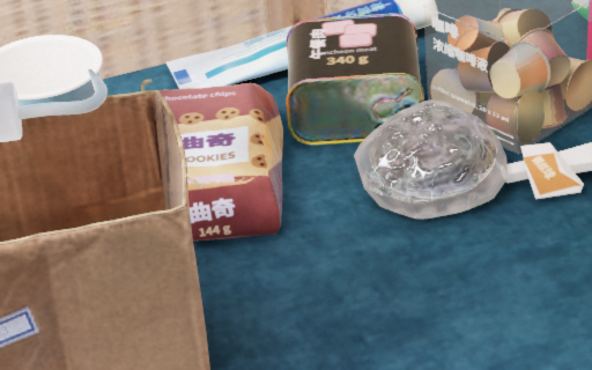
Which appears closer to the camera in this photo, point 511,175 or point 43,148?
point 43,148

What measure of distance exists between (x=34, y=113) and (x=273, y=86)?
0.42 m

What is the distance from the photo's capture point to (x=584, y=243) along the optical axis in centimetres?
116.4

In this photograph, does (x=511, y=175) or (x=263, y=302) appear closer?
(x=263, y=302)

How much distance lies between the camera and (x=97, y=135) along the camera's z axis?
41.91 inches

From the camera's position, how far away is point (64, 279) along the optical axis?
3.125 feet

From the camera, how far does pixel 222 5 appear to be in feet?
6.73

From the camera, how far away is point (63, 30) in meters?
2.02

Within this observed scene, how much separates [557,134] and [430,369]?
26.2 cm

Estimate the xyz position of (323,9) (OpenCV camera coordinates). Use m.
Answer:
(0.030, -0.191, 2.057)

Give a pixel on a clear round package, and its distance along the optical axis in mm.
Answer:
(433, 157), 1181 mm

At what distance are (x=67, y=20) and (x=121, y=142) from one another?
969 mm

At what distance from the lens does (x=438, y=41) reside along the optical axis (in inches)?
49.74

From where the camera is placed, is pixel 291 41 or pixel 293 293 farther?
pixel 291 41

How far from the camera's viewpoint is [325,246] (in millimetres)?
1183

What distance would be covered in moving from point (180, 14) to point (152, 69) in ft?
2.17

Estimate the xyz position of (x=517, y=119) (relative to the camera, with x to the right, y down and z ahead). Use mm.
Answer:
(146, -43, 1237)

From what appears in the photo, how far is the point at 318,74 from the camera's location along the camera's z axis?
4.145 ft
